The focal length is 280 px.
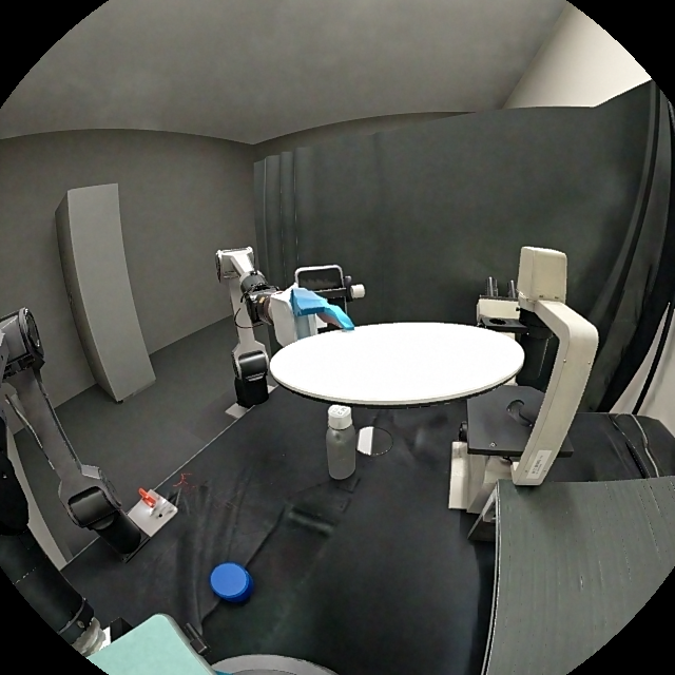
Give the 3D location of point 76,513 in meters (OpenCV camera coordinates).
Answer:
(-0.402, 0.271, 0.235)

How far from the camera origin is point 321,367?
15.7cm

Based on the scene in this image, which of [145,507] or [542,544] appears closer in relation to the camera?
[542,544]

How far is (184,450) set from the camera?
58.1cm

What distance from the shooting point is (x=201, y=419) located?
0.751 meters

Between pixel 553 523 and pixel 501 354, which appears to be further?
pixel 553 523

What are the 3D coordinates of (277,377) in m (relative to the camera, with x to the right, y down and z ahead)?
(-0.032, 0.021, 0.148)

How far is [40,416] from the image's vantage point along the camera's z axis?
0.736 feet

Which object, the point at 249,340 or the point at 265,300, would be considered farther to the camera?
the point at 249,340

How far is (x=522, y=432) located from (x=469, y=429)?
89 mm

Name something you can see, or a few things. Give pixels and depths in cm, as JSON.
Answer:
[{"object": "disc", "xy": [465, 369], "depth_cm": 12.8}, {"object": "petri dish lid", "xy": [379, 444], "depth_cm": 59.0}, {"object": "bottle", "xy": [336, 447], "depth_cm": 47.1}, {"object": "blue cylinder", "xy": [234, 581], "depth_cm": 27.9}, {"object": "beige microscope", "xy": [518, 443], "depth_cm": 33.3}]

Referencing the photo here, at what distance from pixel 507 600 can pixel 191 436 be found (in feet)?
2.394

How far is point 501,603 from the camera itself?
152mm

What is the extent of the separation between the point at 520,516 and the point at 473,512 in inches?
6.93

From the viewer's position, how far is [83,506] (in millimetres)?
248

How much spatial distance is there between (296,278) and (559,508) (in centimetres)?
50.2

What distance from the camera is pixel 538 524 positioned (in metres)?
0.226

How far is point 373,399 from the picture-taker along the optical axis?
0.363ft
